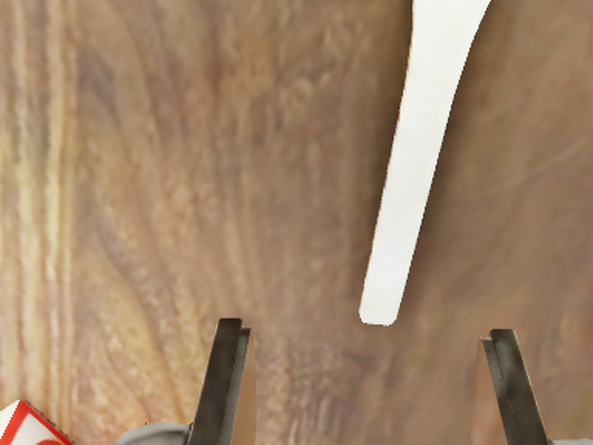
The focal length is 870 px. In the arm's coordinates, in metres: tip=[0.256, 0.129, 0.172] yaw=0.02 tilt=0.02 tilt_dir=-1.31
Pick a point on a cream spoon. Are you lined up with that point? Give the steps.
Cream spoon: pixel (408, 180)
Where the gripper would land: (346, 185)
Error right in the picture ≈ 0.015 m
Error up in the picture ≈ 0.005 m
Picture right, in the arm's axes = (cos(yaw), sin(yaw)) = (cos(0.02), sin(0.02)) = (1.000, 0.020)
Picture up, in the arm's axes = (-sin(yaw), cos(yaw)) = (-0.020, 1.000)
Move = error right × picture right + error up × picture up = 0.015 × (1.000, 0.020) + 0.005 × (-0.020, 1.000) = (0.015, 0.005) m
Target = tip + move = (0.256, 0.129) + (0.015, 0.005) = (0.271, 0.134) m
Length of the move = √(0.015² + 0.005²) = 0.016 m
Lined up (within 0.02 m)? 0.016 < 0.02, so yes
